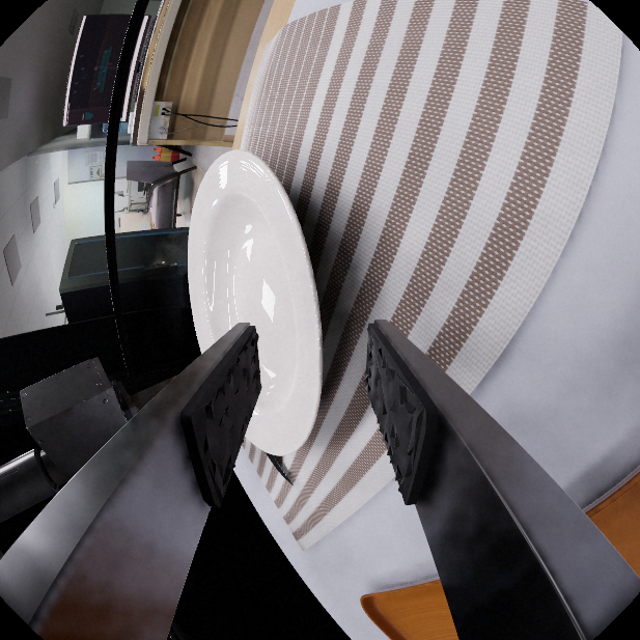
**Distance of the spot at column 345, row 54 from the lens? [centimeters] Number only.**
11.0

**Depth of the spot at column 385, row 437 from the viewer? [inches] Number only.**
2.4

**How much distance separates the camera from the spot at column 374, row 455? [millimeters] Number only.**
150

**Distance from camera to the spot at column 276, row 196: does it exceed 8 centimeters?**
Yep.

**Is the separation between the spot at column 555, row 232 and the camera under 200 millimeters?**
Yep.

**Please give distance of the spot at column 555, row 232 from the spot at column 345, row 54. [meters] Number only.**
0.138

